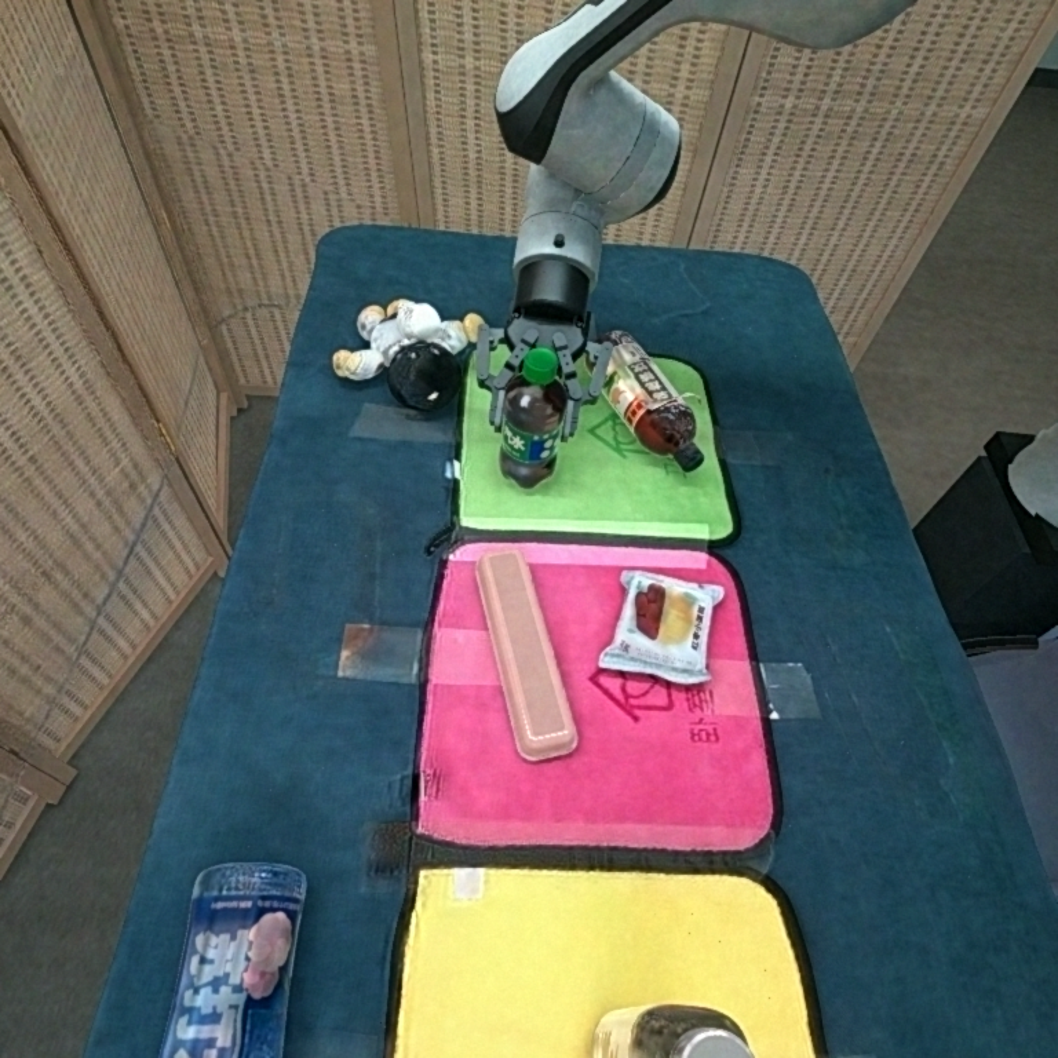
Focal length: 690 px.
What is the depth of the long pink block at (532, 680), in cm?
62.4
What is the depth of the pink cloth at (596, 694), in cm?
61.2
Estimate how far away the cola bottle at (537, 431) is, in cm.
67.7
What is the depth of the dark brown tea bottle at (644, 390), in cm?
74.8
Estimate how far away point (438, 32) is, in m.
1.07
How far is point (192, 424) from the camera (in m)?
1.39
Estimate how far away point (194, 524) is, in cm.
130.5
